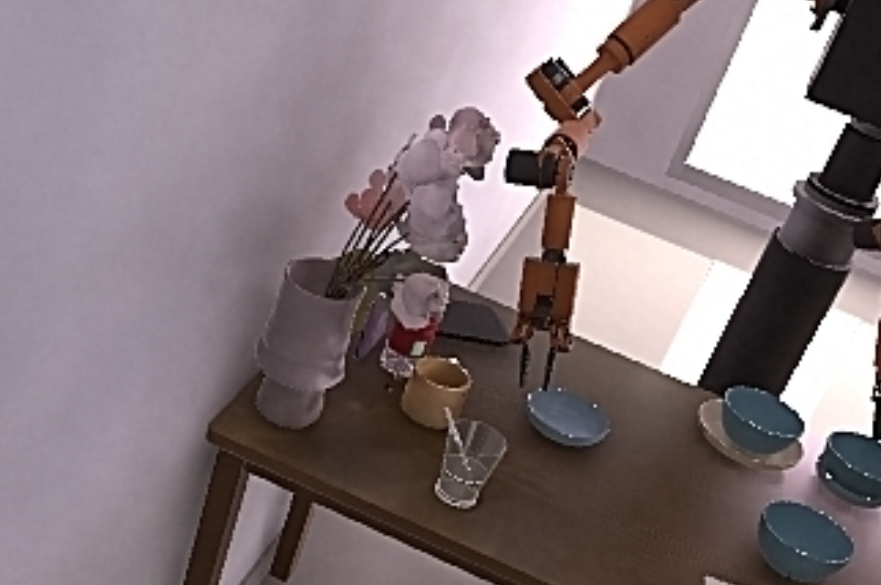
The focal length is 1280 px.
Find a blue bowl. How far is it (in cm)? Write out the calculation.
Position in the image: (805, 531)
Edges: (758, 522), (845, 565)
Size in the image = √((845 − 758)² + (565 − 522)²) = 97 px
Real size ≈ 13.4 cm
Distance from the camera = focal length × real size / size in the image = 1280 × 13.4 / 97 = 176.8 cm
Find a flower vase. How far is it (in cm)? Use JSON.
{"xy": [288, 392], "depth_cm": 182.0}
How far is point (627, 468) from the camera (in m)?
2.028
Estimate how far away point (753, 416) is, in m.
2.224
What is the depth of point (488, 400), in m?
2.080
